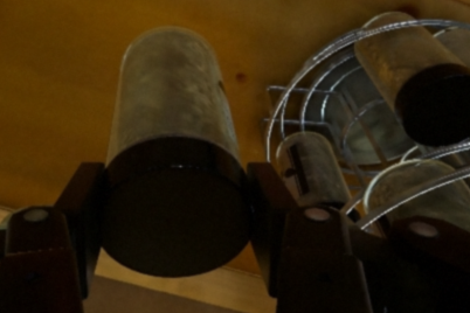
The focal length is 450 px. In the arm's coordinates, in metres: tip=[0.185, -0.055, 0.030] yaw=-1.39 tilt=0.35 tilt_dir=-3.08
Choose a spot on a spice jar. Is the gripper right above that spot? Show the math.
Spice jar: pixel (175, 82)
Going straight down, the gripper lands at: (180, 78)
Offset right in the image ≈ -0.001 m
Offset up in the image ≈ 0.024 m
Image right, in the arm's axes = (cos(yaw), sin(yaw)) = (cos(-1.39), sin(-1.39)) = (0.180, -0.984)
Image up, in the arm's axes = (-sin(yaw), cos(yaw)) = (0.984, 0.180)
Move = offset right × image right + offset up × image up = -0.001 × (0.180, -0.984) + 0.024 × (0.984, 0.180) = (0.023, 0.005) m
Goal = tip + move = (0.185, -0.055) + (0.023, 0.005) = (0.208, -0.050) m
Distance to move = √(0.023² + 0.005²) = 0.024 m
Lined up (within 0.02 m)? 0.024 ≥ 0.02, so no
